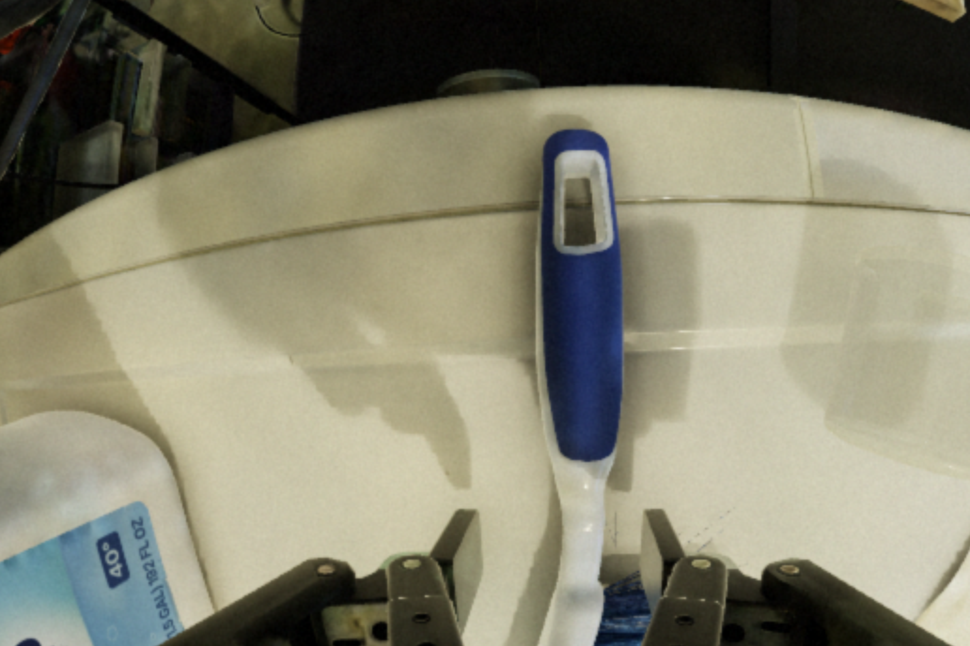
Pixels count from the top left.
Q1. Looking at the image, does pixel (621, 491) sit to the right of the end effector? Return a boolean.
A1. true

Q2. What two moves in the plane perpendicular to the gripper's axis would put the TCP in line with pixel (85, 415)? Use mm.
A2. left 211 and up 28

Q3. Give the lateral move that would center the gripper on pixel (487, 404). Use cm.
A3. left 2.4

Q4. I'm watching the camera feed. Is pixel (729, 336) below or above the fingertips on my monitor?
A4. above

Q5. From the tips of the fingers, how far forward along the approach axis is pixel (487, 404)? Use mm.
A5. 26

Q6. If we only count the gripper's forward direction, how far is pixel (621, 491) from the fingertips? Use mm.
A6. 25

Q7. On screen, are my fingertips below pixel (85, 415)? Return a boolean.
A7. true

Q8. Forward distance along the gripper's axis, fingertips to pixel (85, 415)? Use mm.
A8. 16

